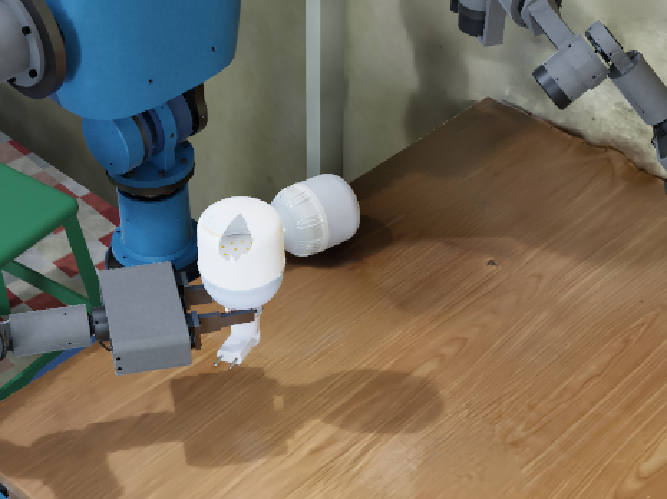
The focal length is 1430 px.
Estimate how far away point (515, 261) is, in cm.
190.6
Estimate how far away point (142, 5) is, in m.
1.71
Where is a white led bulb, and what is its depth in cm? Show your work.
Position in the image: (230, 248)
Endpoints: (239, 196), (243, 309)
Size in the image = √((243 - 239)² + (309 - 196)²) = 113 px
Real size ≈ 12.3 cm
Distance = focal length · real size / size in the image = 1430 · 12.3 / 113 = 155.7 cm
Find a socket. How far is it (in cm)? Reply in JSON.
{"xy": [241, 336], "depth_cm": 162.8}
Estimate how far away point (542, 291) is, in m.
1.86
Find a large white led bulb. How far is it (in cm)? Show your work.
Position in the image: (317, 204)
Endpoints: (306, 180), (328, 248)
Size in the image = √((328 - 306)² + (248 - 180)²) = 71 px
Real size ≈ 9.3 cm
Distance = focal length · real size / size in the image = 1430 · 9.3 / 71 = 187.3 cm
